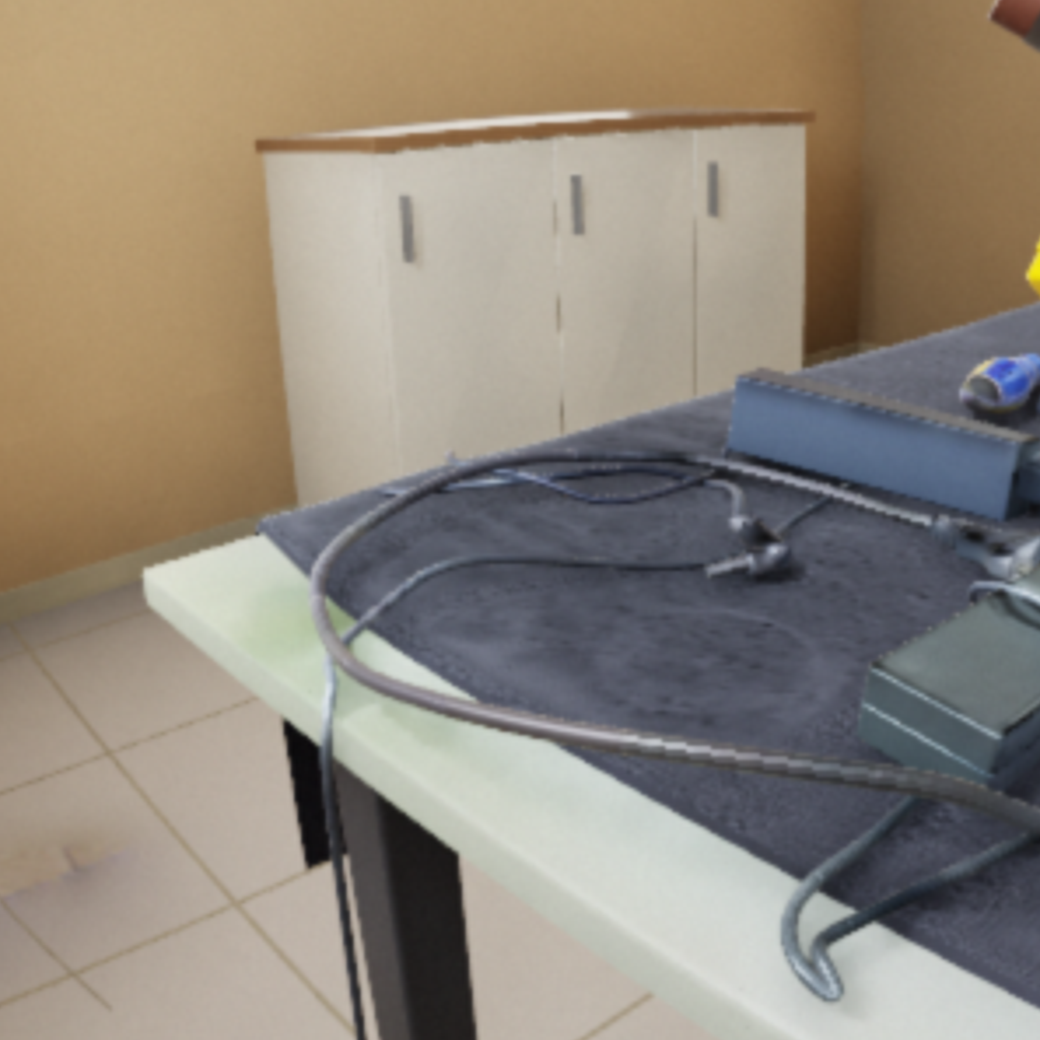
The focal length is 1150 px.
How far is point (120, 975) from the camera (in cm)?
123.1
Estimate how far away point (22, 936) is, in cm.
128.6
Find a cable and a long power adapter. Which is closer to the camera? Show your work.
Cable: at (765, 555), depth ≈ 41.5 cm
Long power adapter: at (961, 463), depth ≈ 46.5 cm
Comparison: 41.5 < 46.5
Answer: cable
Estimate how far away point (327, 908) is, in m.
1.352
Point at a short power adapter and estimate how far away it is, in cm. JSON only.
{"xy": [992, 719], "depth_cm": 27.9}
